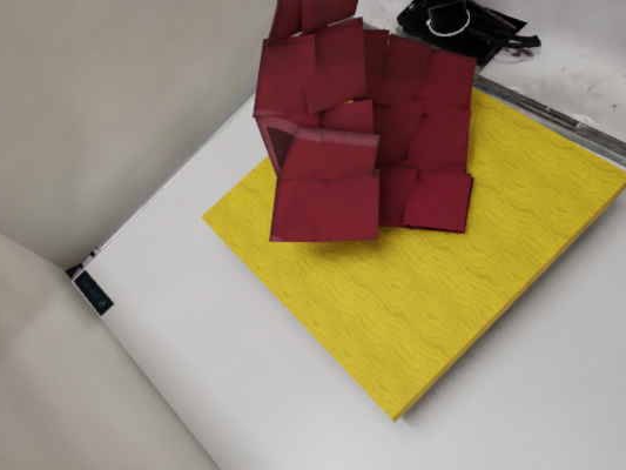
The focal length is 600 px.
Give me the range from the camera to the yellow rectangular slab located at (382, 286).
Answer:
31.2in
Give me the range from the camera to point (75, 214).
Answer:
42.4in
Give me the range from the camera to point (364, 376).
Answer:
29.2in
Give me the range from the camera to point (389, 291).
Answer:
30.9in
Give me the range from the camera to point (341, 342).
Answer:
30.4in
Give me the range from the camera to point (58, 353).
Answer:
28.7in
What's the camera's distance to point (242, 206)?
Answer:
36.6in
